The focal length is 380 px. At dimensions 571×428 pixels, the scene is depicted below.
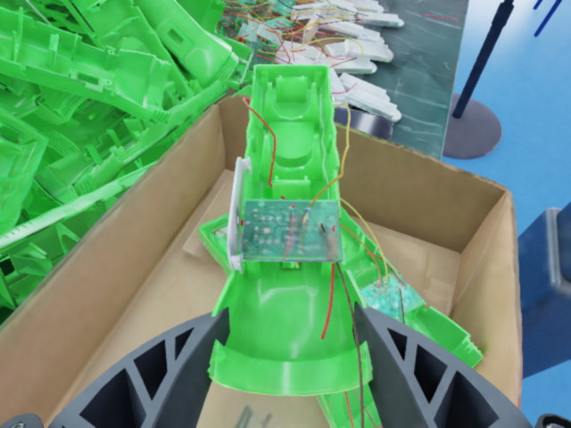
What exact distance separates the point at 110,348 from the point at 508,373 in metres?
0.229

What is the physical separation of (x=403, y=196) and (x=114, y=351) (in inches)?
8.82

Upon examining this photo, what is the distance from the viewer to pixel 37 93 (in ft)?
1.013

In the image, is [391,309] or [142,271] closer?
[391,309]

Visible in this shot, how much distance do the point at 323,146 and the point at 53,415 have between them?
216 mm

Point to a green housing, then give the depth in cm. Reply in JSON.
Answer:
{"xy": [143, 80], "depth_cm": 28.6}

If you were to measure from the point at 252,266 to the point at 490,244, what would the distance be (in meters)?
0.182

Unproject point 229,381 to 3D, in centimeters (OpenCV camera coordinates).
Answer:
(-1.8, 5.3, 12.2)

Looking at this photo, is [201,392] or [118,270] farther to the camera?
[118,270]

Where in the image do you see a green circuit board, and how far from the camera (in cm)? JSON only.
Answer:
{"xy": [321, 232], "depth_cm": 14.0}

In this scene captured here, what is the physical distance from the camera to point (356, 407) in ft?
0.750

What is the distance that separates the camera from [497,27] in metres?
1.126

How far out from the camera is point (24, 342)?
0.597 feet

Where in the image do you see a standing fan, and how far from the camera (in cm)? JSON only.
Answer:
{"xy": [471, 142], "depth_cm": 135.5}

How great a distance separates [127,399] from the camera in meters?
0.097

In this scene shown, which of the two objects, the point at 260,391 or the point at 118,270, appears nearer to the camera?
the point at 260,391

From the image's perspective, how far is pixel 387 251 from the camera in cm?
28.5

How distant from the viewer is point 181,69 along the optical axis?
32.2 cm

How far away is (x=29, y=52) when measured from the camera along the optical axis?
24.1 cm

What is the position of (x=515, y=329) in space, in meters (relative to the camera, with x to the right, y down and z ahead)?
(0.114, 0.057, 0.191)
